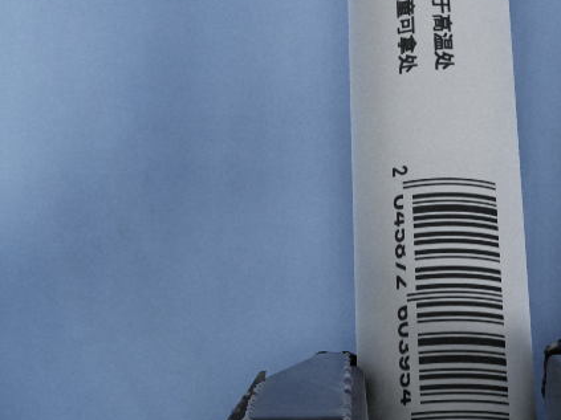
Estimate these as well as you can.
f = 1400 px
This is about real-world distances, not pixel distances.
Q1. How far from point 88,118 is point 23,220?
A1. 0.5 in.

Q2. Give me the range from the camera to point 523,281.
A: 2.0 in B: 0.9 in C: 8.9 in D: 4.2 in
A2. D

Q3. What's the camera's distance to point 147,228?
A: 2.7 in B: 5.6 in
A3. B

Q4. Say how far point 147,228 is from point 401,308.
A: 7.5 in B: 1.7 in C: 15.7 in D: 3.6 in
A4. B

